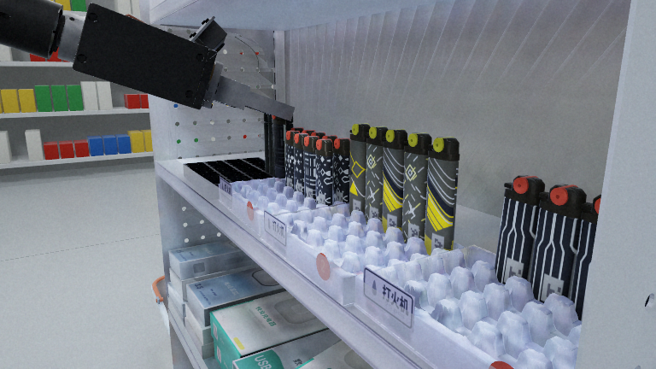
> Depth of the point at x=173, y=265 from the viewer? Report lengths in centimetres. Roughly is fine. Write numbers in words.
sixty-three centimetres
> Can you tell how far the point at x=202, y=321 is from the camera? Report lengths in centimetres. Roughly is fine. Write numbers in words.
fifty-four centimetres
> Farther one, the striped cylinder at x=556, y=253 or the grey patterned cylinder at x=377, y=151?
the grey patterned cylinder
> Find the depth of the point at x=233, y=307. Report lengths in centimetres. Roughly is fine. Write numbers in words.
fifty-four centimetres
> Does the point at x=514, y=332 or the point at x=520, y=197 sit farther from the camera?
the point at x=520, y=197
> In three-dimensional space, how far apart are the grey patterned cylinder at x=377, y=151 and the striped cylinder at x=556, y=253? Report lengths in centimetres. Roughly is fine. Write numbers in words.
fourteen centimetres
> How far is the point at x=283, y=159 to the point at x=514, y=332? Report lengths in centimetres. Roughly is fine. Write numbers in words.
twenty-eight centimetres
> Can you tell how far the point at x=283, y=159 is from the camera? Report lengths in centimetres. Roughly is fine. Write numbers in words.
forty-three centimetres
